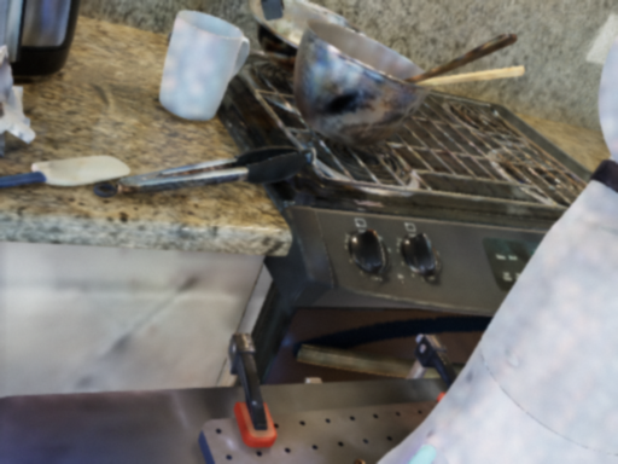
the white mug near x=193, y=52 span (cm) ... 14.7
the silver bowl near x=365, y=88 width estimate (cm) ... 17.1
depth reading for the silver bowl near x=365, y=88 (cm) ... 88.2
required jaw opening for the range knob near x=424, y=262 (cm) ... 3.9
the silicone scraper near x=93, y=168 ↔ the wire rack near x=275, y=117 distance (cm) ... 31.8
